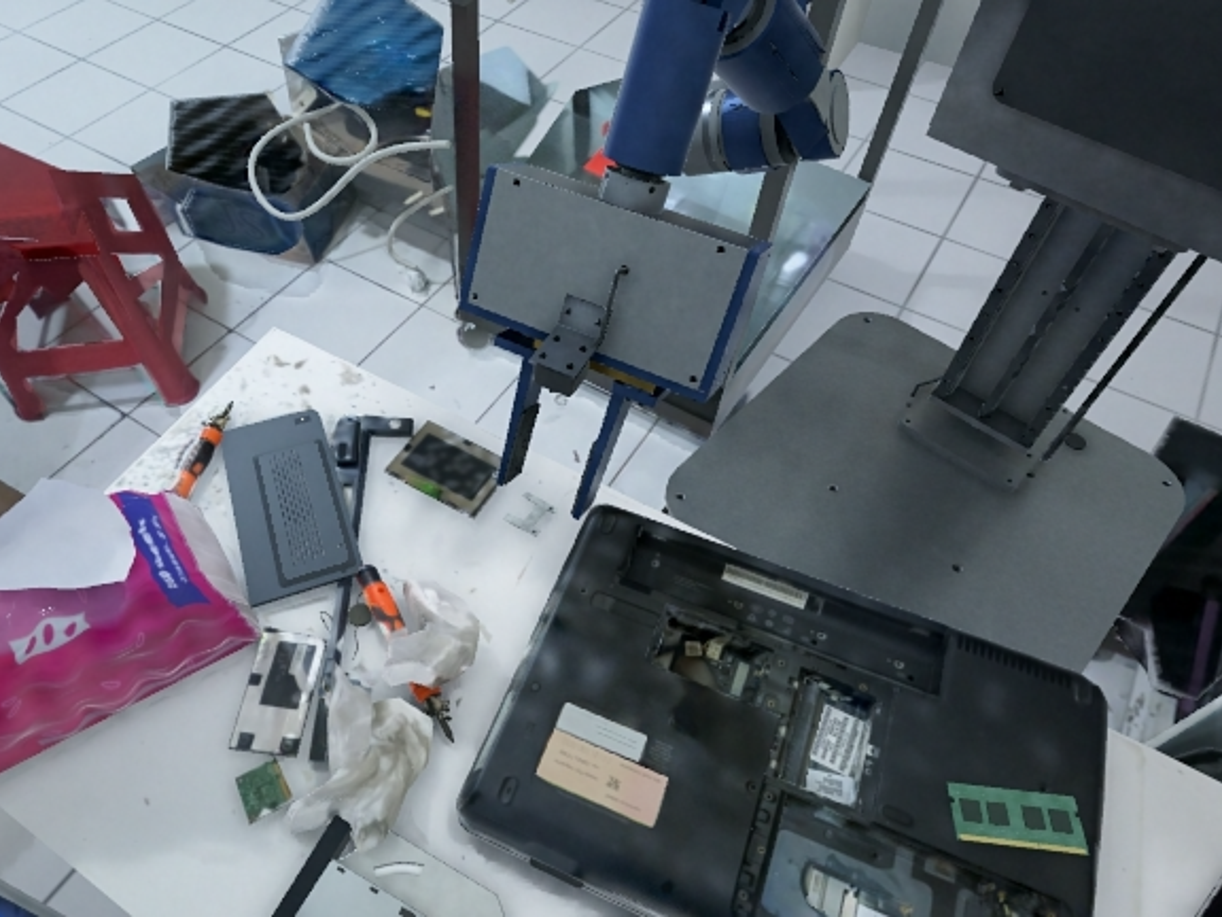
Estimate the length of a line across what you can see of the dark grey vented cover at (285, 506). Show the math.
True span ~ 7.7 cm
Endpoints: (234, 519), (343, 492)
Span in the image = sqrt((343 - 234)**2 + (519 - 492)**2) = 112 px
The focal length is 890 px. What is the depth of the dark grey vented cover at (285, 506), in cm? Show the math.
Depth = focal length * true span / span in the image = 890 * 7.7 / 112 = 61.2 cm
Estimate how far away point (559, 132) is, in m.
1.769
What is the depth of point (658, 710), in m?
0.503
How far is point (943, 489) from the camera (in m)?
1.186
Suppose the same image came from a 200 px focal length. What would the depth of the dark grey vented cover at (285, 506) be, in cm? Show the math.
Depth = focal length * true span / span in the image = 200 * 7.7 / 112 = 13.8 cm
